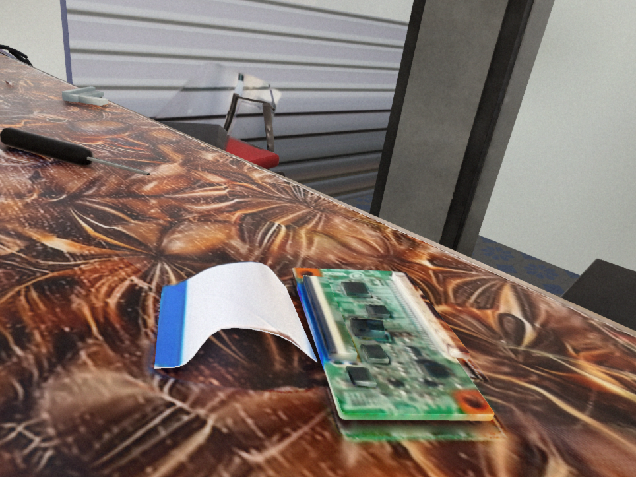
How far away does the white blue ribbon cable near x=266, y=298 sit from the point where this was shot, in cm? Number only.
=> 10.9
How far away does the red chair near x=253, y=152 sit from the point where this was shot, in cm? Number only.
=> 149.5
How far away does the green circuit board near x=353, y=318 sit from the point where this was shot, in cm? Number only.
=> 11.4
